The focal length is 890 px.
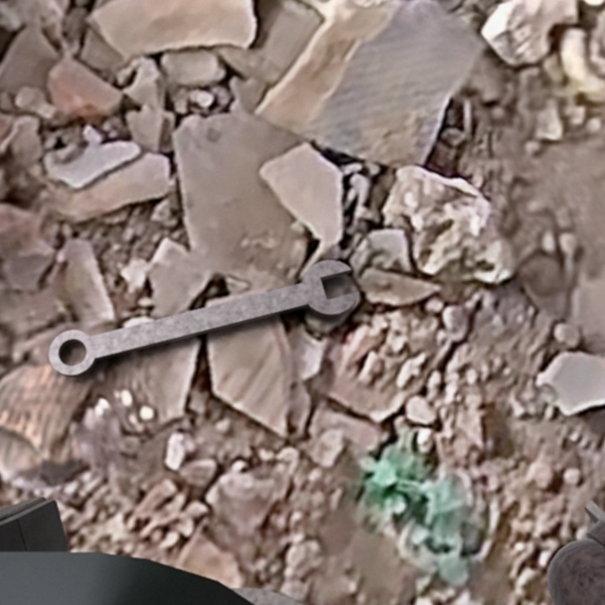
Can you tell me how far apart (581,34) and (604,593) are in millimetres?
264

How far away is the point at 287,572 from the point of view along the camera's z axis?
33.7cm

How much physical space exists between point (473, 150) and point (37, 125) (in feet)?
0.619

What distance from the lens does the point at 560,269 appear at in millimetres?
372

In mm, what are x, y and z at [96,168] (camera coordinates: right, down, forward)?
(-87, -57, 374)

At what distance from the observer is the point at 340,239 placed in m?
0.368

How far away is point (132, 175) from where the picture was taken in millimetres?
375

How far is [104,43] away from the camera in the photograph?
0.398 m

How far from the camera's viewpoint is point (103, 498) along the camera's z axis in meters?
0.333

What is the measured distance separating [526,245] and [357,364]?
0.088 meters

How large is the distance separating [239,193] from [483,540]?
0.562ft

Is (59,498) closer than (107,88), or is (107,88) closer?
(59,498)

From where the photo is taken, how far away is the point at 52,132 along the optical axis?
37.9 cm

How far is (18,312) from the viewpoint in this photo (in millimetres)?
351

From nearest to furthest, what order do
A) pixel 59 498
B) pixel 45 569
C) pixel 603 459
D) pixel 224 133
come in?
1. pixel 45 569
2. pixel 59 498
3. pixel 603 459
4. pixel 224 133

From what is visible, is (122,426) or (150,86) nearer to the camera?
(122,426)

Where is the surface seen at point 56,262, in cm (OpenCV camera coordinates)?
(-10.0, -1.6, 36.0)
